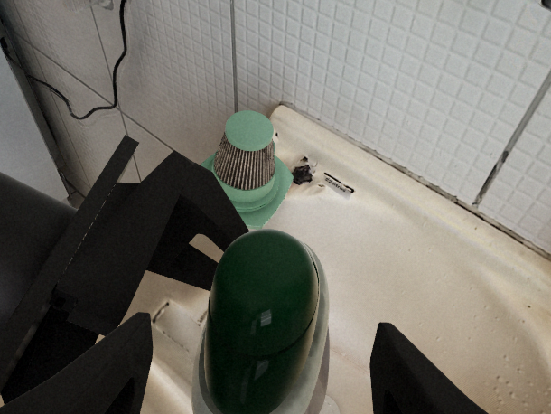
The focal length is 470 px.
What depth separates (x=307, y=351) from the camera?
0.14 m

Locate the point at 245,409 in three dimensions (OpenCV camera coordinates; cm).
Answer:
(-0.8, 5.5, 12.6)

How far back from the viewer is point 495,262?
481mm

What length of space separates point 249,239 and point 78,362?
0.190ft

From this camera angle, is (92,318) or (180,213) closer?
(92,318)

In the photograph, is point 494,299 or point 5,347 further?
point 494,299

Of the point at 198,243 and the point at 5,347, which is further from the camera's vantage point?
the point at 198,243

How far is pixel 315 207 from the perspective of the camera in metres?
0.55

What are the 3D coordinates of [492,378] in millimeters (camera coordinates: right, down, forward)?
(228, 179, 491)

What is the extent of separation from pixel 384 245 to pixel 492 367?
172 mm

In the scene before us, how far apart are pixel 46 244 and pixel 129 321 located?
56 mm

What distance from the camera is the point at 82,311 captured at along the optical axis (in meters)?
0.14

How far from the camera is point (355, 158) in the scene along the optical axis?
541mm

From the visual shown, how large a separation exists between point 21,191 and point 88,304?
0.150 ft

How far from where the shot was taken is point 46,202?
0.15 m

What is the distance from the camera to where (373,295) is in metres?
0.61

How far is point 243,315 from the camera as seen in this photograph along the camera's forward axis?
0.12 m
